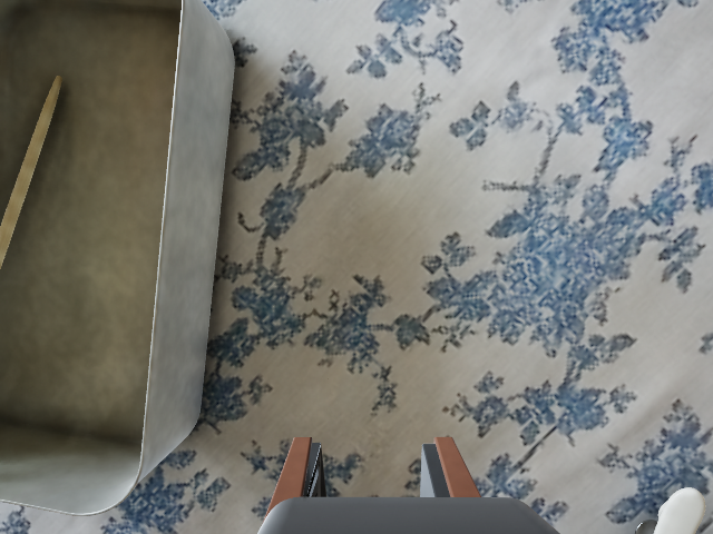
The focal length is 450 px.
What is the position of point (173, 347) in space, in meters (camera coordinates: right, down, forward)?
(-0.074, 0.033, 0.181)

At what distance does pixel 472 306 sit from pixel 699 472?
5.03 inches

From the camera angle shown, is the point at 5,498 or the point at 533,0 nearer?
the point at 5,498

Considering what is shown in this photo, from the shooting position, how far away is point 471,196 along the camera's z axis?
0.679 ft

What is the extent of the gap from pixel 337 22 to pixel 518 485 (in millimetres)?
234

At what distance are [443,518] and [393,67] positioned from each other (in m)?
0.206

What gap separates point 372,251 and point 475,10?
119 millimetres

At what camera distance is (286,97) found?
211 millimetres

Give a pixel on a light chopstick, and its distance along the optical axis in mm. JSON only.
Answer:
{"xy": [38, 135], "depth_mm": 207}

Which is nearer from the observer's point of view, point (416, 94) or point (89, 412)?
point (416, 94)

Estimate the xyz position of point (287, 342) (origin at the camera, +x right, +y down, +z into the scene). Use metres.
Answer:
(-0.033, 0.037, 0.218)

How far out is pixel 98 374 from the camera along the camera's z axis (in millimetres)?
226

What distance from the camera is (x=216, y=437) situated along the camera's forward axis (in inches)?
8.80

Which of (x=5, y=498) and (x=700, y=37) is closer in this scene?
(x=5, y=498)

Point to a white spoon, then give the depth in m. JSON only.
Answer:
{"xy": [690, 513], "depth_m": 0.184}

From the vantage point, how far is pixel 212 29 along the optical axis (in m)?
0.182

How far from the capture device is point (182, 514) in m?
0.227

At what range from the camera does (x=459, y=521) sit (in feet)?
0.108

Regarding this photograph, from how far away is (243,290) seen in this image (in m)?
0.218
